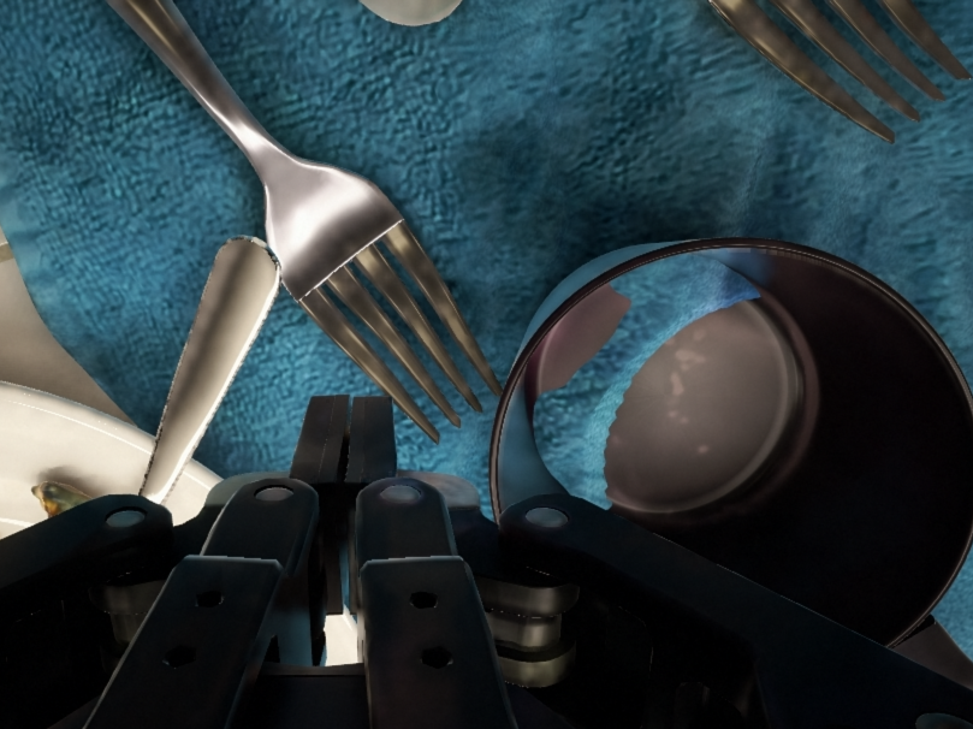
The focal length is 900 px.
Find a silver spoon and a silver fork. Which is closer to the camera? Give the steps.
Silver spoon: at (237, 297), depth ≈ 17.5 cm
Silver fork: at (320, 242), depth ≈ 19.6 cm
Comparison: 17.5 < 19.6
Closer: silver spoon
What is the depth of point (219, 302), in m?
0.176
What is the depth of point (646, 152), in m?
0.188
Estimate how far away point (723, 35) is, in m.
0.181
